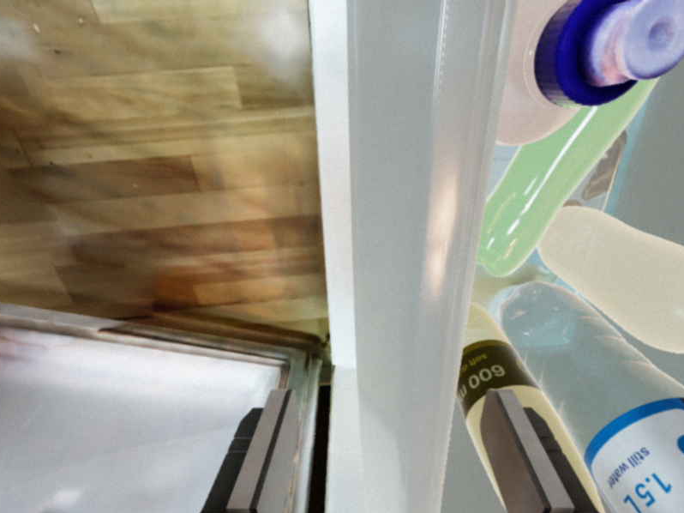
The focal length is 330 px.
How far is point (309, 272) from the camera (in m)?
0.44
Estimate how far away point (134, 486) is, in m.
0.28
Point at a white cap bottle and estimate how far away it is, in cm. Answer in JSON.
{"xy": [659, 305], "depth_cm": 19.0}
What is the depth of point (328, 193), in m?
0.32
